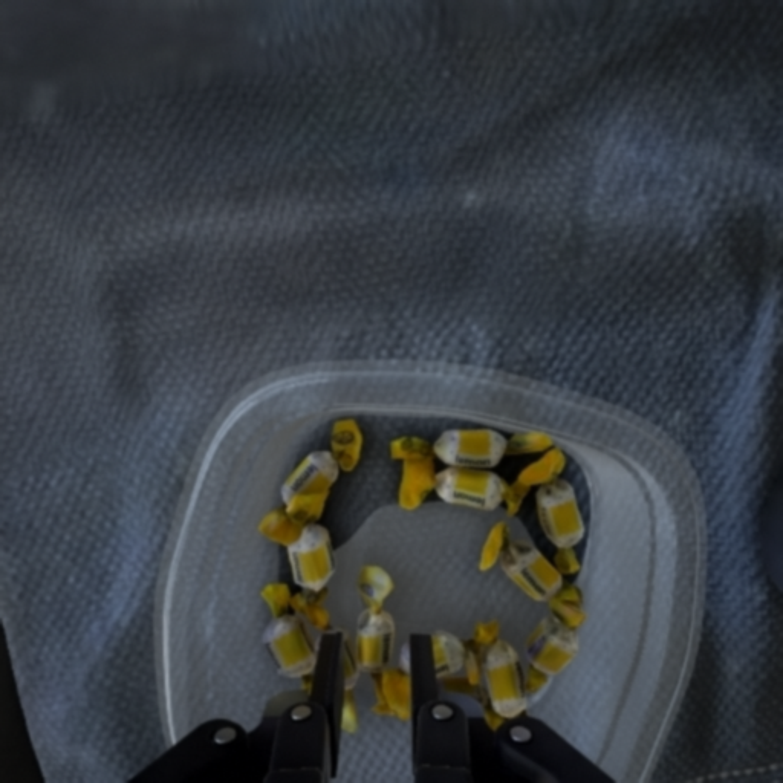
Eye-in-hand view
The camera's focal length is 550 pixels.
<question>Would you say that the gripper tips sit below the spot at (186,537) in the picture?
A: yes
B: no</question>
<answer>A</answer>
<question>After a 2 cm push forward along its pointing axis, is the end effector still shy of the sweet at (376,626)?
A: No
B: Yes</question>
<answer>B</answer>
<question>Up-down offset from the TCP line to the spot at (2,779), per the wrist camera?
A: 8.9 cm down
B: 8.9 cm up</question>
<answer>A</answer>
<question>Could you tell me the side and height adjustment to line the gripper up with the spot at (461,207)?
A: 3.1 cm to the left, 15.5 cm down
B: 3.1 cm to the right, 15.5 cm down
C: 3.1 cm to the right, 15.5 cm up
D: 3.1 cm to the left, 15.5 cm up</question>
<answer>C</answer>
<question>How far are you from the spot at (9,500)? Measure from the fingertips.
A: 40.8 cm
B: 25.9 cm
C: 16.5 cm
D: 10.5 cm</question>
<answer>C</answer>
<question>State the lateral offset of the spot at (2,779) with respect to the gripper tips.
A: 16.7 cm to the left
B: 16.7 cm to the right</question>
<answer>A</answer>
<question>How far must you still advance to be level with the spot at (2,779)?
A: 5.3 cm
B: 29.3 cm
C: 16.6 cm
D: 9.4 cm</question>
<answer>A</answer>
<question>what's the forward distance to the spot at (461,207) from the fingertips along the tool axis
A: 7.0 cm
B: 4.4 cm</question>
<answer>B</answer>
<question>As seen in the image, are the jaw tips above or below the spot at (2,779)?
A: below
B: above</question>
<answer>B</answer>
